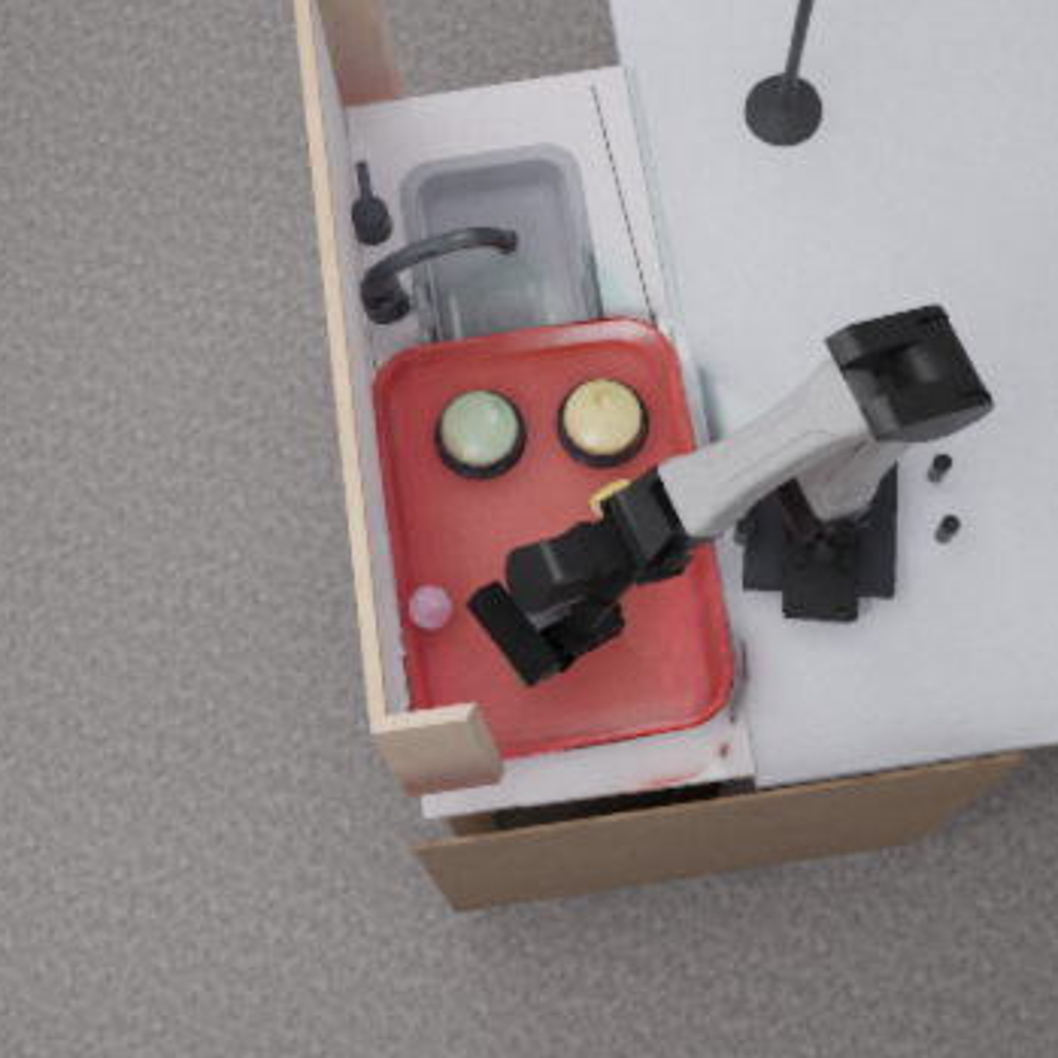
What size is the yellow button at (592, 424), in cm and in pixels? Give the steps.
Actual span ≈ 9.1 cm
Edges: (555, 424), (647, 424)
Apparent span = 647 − 555 = 92 px
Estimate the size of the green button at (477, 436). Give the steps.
Actual span ≈ 8.8 cm
Edges: (434, 436), (526, 436)
Apparent span = 526 − 434 = 92 px
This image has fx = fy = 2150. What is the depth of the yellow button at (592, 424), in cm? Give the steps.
Depth = focal length × actual span ÷ apparent span = 2150 × 9.1 ÷ 92 = 212.7 cm
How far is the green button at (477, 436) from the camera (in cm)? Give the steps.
Depth = focal length × actual span ÷ apparent span = 2150 × 8.8 ÷ 92 = 205.7 cm
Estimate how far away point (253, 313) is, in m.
2.933
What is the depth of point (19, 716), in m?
2.782
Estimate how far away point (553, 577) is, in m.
1.736
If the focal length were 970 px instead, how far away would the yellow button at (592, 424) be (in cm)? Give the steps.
Depth = focal length × actual span ÷ apparent span = 970 × 9.1 ÷ 92 = 95.9 cm
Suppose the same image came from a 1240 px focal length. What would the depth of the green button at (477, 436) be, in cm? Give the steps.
Depth = focal length × actual span ÷ apparent span = 1240 × 8.8 ÷ 92 = 118.6 cm
